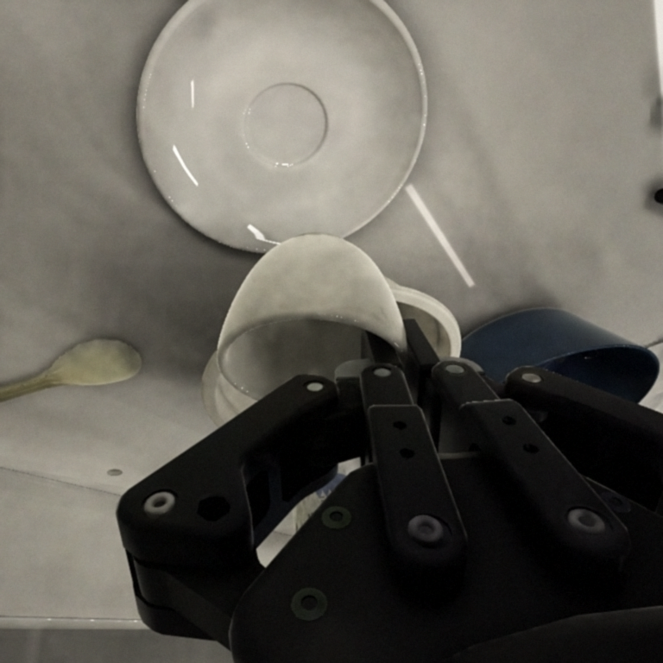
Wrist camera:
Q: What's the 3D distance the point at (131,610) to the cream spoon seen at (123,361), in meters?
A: 0.230 meters or so.
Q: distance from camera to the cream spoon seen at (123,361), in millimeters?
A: It's roughly 299 millimeters from the lens.
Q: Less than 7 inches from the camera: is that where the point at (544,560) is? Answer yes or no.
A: yes
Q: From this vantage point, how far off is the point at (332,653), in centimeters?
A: About 6.2 centimeters from the camera.
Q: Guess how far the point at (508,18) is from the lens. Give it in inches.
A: 8.1 inches.
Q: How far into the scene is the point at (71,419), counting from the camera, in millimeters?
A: Approximately 340 millimeters.
